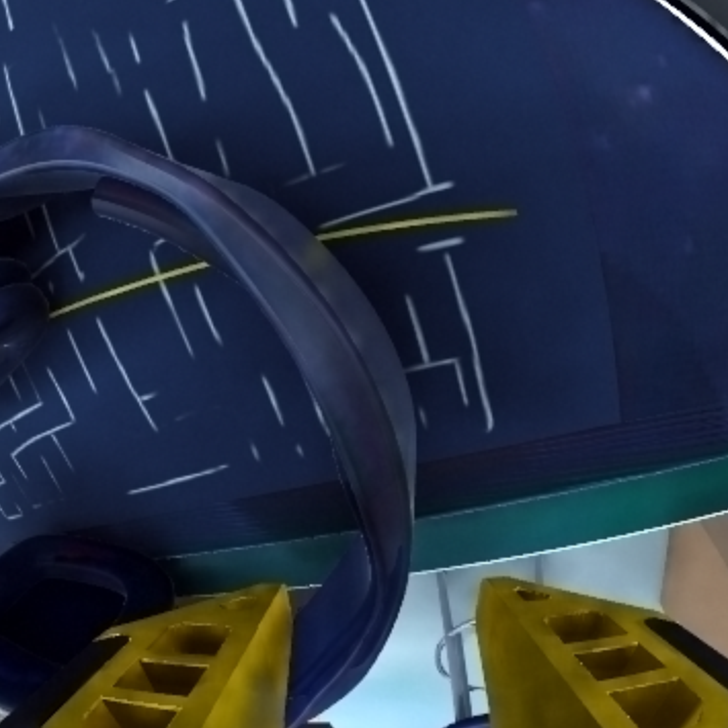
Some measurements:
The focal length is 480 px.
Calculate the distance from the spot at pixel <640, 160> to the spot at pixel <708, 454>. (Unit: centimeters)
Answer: The distance is about 8.7 cm.
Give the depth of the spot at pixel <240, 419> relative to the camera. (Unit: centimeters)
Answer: It's 13.9 cm away.
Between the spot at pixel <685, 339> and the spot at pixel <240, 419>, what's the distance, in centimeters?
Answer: Just about 12.9 cm.
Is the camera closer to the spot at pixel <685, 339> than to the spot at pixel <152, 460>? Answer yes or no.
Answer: yes
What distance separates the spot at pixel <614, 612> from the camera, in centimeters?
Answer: Roughly 6.3 cm.
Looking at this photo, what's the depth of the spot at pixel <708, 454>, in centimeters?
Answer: It's roughly 11.9 cm from the lens.
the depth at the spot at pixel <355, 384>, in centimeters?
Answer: Depth: 8.2 cm.
